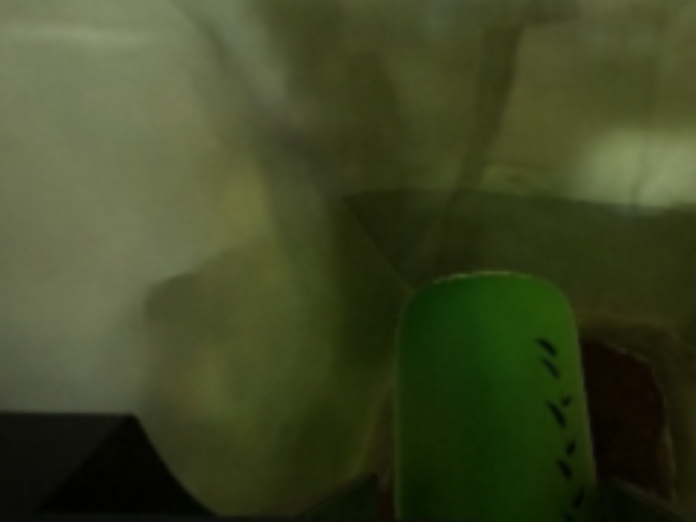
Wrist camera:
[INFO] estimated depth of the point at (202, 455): 110 mm
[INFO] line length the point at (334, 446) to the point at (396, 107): 106 mm
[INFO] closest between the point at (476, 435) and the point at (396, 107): the point at (396, 107)
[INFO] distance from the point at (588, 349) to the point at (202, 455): 156 mm
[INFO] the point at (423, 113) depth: 102 mm
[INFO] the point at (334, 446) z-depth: 160 mm
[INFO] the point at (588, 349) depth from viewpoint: 196 mm
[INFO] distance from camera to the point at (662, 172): 102 mm
